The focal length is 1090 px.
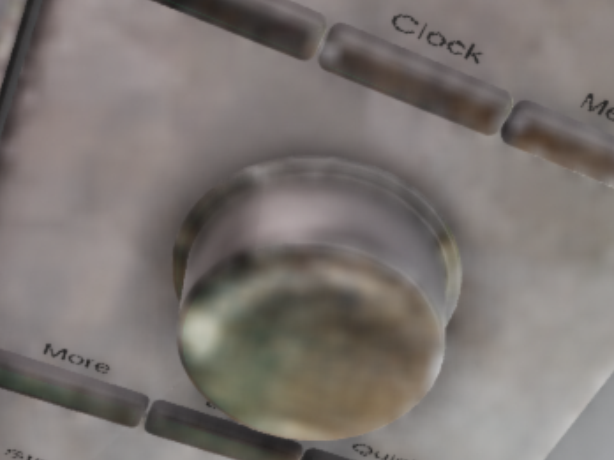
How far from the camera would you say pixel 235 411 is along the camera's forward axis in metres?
0.13

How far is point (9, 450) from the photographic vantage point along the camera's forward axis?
0.16 m

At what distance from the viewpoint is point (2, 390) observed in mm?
152

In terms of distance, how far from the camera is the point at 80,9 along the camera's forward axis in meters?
0.12

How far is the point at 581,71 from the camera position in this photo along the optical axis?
0.12 meters

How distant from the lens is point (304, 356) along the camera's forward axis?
0.413 ft

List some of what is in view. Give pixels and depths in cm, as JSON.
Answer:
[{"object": "microwave dial", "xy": [353, 291], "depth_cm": 12.0}]

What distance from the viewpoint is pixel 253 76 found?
4.75 inches

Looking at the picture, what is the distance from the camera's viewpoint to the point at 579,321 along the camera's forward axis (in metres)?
0.14

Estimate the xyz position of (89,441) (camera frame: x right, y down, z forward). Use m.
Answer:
(-0.030, 0.030, 0.157)

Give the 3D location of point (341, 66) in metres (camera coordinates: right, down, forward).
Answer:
(0.004, -0.018, 0.117)

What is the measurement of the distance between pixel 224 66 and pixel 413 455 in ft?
0.22
